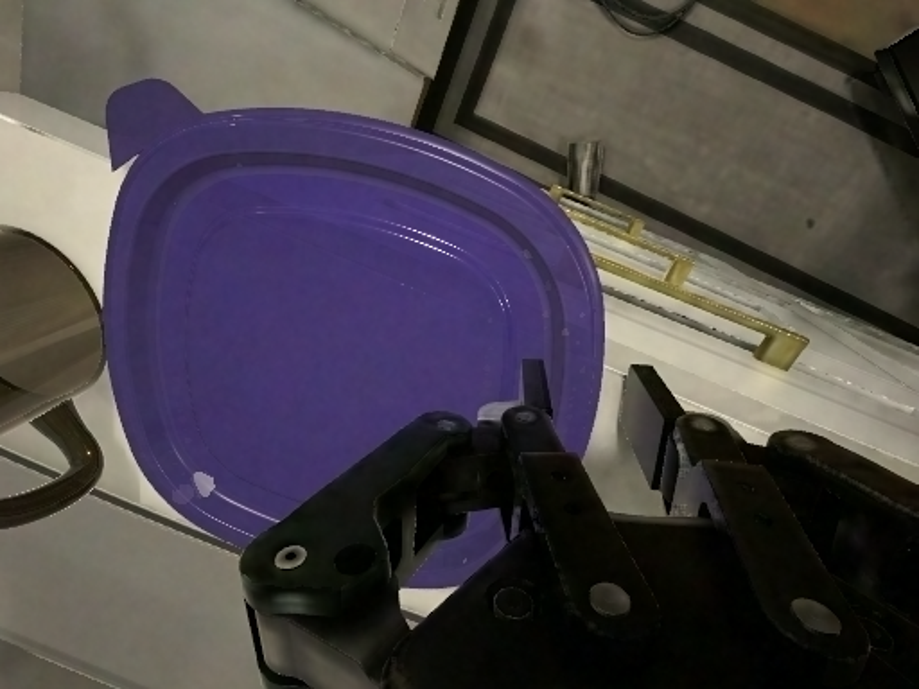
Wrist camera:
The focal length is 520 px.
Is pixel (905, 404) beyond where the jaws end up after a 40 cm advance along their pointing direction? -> Nope.
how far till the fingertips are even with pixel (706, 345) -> About 12.9 cm.
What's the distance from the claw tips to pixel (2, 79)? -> About 24.9 cm.
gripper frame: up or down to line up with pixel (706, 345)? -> Down.
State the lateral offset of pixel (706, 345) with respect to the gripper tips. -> Right by 9.2 cm.
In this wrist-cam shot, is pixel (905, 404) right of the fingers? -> Yep.
